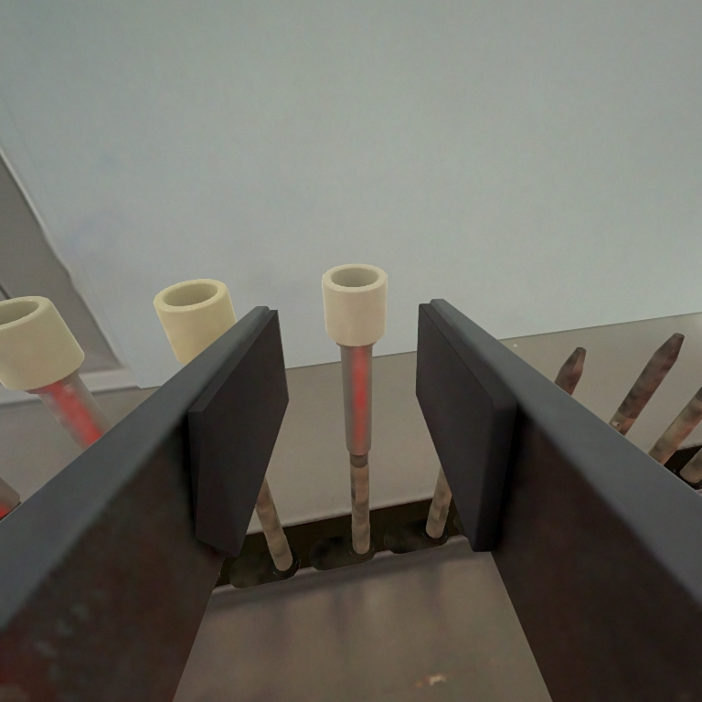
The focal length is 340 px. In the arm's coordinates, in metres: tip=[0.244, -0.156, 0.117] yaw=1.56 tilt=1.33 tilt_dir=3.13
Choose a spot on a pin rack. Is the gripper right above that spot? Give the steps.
Pin rack: at (319, 554)
Where the gripper would land: (360, 591)
Offset right in the picture ~ -0.026 m
Offset up in the picture ~ 0.021 m
Picture right, in the arm's axes = (cos(yaw), sin(yaw)) = (cos(1.56), sin(1.56)) = (0.011, 1.000)
Picture up, in the arm's axes = (-sin(yaw), cos(yaw)) = (-1.000, 0.011)
Move = offset right * picture right + offset up * picture up = -0.026 * (0.011, 1.000) + 0.021 * (-1.000, 0.011) = (-0.021, -0.026) m
Goal = tip + move = (0.244, -0.156) + (-0.021, -0.026) = (0.223, -0.182) m
Length of the move = sqrt((-0.021)**2 + (-0.026)**2) = 0.033 m
Lined up (within 0.02 m)? 0.033 >= 0.02, so no
